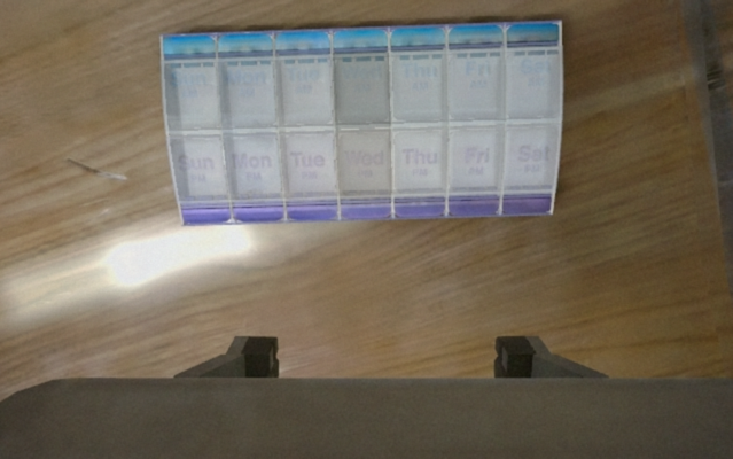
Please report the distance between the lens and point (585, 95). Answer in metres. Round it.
0.34 metres
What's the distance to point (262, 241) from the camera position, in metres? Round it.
0.36 metres
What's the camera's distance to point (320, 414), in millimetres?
132 millimetres
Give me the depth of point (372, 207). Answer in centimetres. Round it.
34 centimetres
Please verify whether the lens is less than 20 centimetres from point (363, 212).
Nope
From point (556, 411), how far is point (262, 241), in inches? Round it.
10 inches
